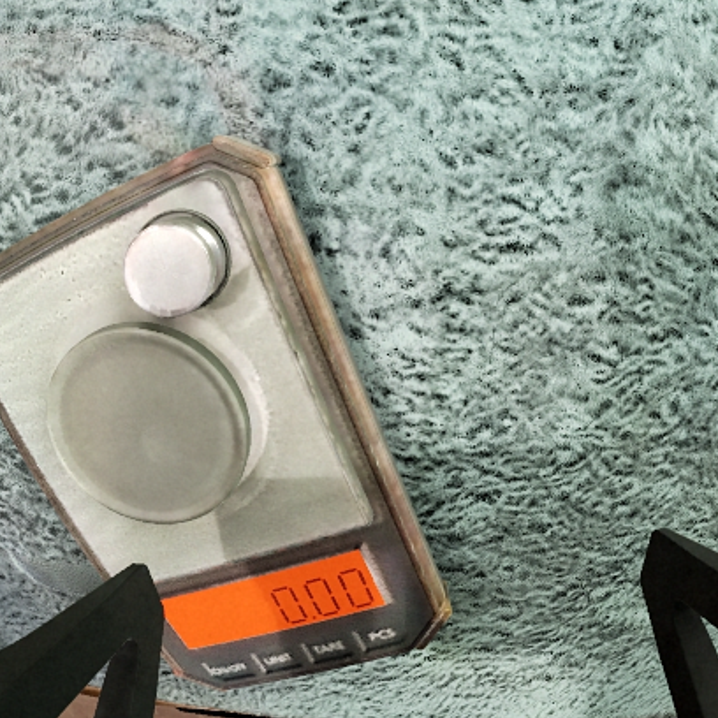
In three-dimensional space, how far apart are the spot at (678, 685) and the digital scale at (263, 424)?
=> About 9.6 cm, straight-line.
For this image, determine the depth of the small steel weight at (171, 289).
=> The small steel weight at (171, 289) sits about 10.0 cm away.
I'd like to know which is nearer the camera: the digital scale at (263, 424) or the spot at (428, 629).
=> The digital scale at (263, 424).
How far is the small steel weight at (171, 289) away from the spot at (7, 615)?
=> Approximately 15.7 cm.
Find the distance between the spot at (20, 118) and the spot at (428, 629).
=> It's about 16.4 cm.
